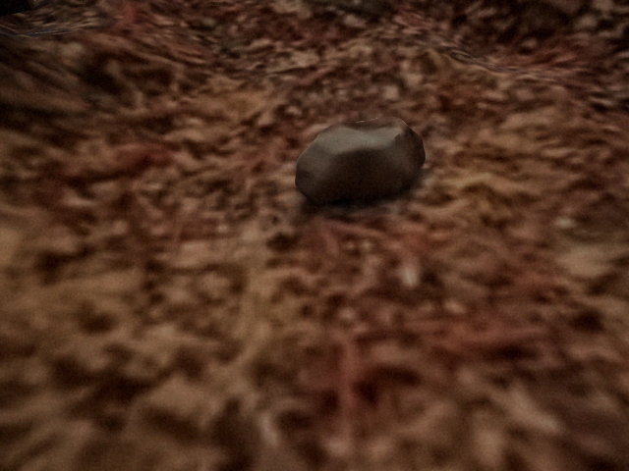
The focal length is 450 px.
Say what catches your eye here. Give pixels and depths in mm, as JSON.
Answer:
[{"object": "small pebble", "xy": [353, 167], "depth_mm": 133}]

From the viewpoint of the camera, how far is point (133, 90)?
0.575ft

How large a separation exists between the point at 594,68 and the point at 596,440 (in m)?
0.150

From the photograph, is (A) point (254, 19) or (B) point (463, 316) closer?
(B) point (463, 316)

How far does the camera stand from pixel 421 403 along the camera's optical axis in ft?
0.304

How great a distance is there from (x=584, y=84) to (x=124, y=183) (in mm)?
169

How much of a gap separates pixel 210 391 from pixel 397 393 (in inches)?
1.61

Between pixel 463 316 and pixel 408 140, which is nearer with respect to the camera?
pixel 463 316

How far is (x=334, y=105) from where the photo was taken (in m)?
0.178

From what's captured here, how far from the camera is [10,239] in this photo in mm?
119

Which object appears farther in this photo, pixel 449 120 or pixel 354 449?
pixel 449 120

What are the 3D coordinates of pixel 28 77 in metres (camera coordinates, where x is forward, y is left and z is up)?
(0.154, 0.099, 0.055)

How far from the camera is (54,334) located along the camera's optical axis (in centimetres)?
10.5

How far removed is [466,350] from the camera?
0.104 meters

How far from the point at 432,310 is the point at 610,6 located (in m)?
0.168

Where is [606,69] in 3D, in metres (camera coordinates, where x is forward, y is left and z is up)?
(0.173, -0.113, 0.064)

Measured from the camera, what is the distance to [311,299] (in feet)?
0.388

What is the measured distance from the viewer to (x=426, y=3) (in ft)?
0.714
